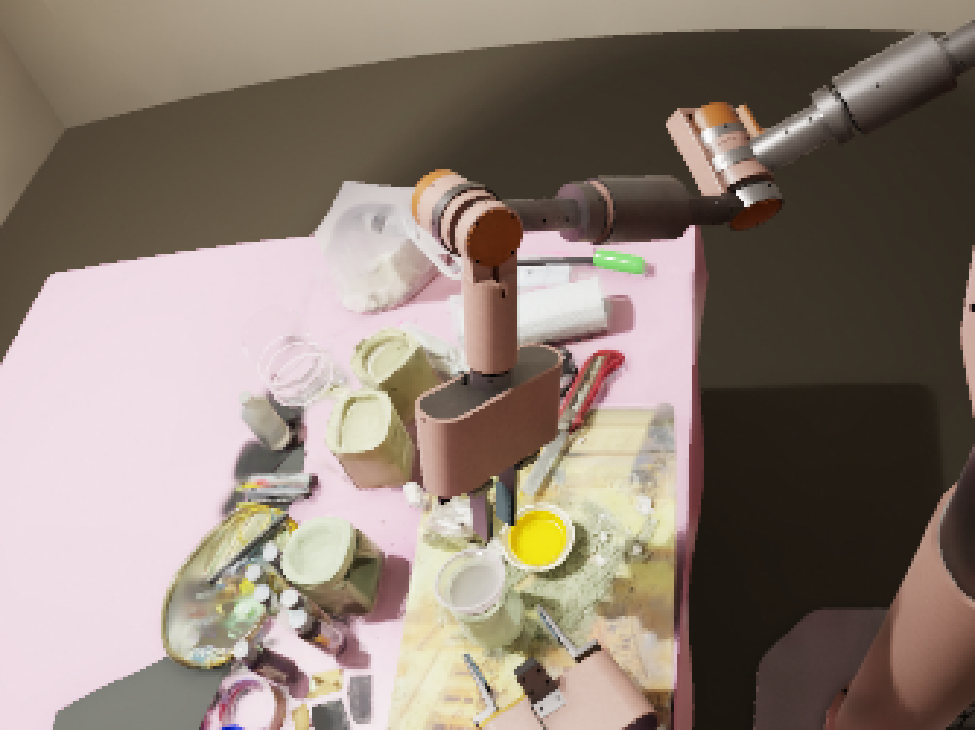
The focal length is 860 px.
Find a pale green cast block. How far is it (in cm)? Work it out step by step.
Position in the image: (360, 424)
Opposite edges: (345, 397), (391, 487)
Size in the image = sqrt((391 - 345)^2 + (487 - 397)^2) = 101 px
Physical size: about 12.3 cm
Depth = focal length * physical size / size in the image = 860 * 12.3 / 101 = 104.7 cm
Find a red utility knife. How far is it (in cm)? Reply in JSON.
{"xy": [594, 383], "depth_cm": 104.3}
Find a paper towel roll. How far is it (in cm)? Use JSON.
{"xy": [582, 296], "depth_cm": 106.5}
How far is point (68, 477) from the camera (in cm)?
120.1
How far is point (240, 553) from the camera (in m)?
1.027
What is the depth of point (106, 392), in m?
1.278
